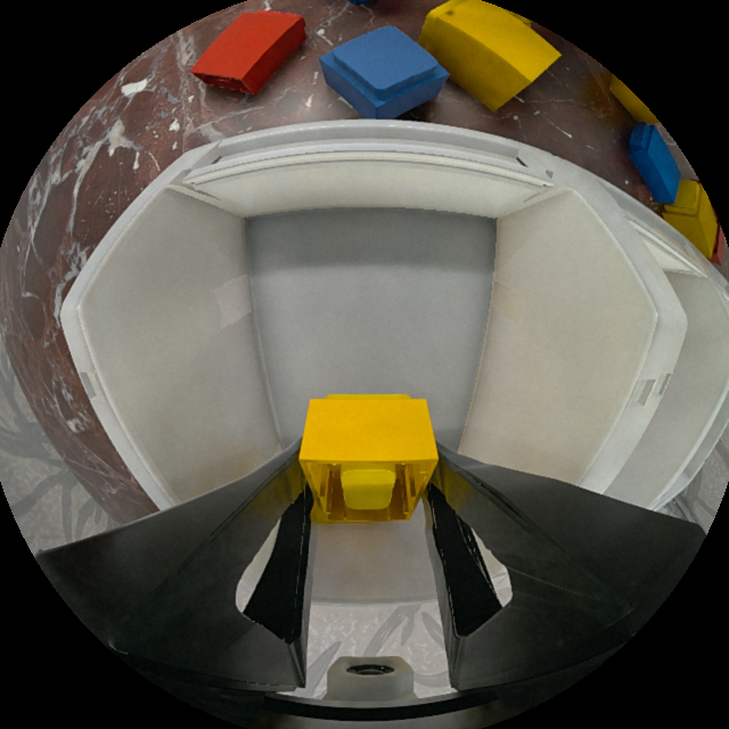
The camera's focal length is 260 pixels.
left or right for the red toy brick located at [254, 89]
Answer:
left
Operator question: how far should I jog the arm left/right and up/down to center on the blue toy brick located at [395, 78] in centimetres?
Answer:
right: 0.9cm, up: 12.2cm
Compute the distance along the gripper's forward axis from the finger tips to the blue toy brick located at [395, 78]. (Unit: centimetres)
Answer:
about 0.9cm
Is the gripper going to be short of the red toy brick located at [254, 89] even after moving 3.9cm in the direction it points?
Answer:
no
